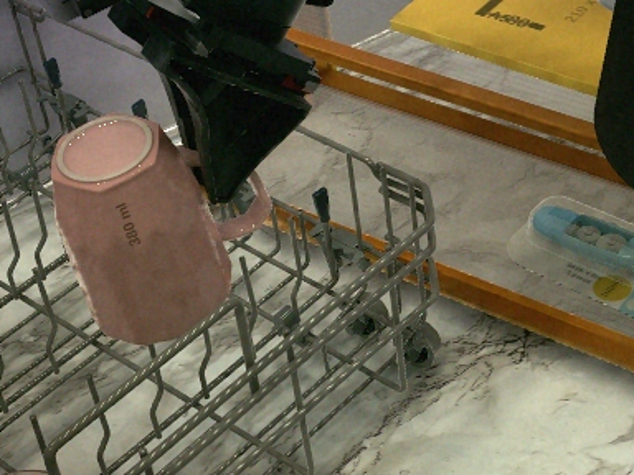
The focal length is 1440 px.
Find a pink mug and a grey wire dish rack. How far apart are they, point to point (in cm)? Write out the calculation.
Pink mug: at (152, 213), depth ≈ 76.3 cm
Grey wire dish rack: at (421, 350), depth ≈ 98.7 cm
Difference in the image plane ≈ 16.9 cm
Depth difference = 98.7 - 76.3 = 22.4 cm
Total distance = sqrt(difference in the image plane^2 + depth difference^2) = sqrt(16.9^2 + 22.4^2) = 28.1 cm
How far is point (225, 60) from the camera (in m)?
0.746
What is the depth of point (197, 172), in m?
0.818
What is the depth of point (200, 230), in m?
0.795
